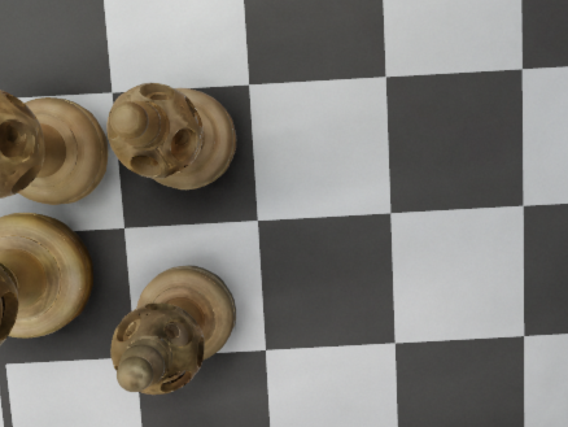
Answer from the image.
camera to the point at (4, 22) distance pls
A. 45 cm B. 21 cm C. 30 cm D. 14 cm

B.

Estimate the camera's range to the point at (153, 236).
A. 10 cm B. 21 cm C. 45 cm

B.

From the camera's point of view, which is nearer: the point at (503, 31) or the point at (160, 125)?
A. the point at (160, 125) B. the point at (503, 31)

A.

